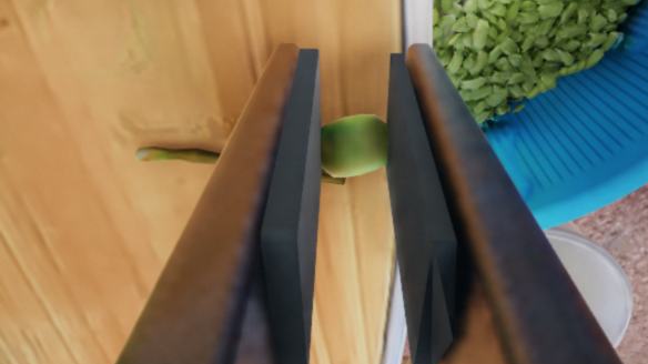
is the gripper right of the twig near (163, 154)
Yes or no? yes
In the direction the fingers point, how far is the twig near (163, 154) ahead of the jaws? The twig near (163, 154) is 0.8 centimeters ahead.
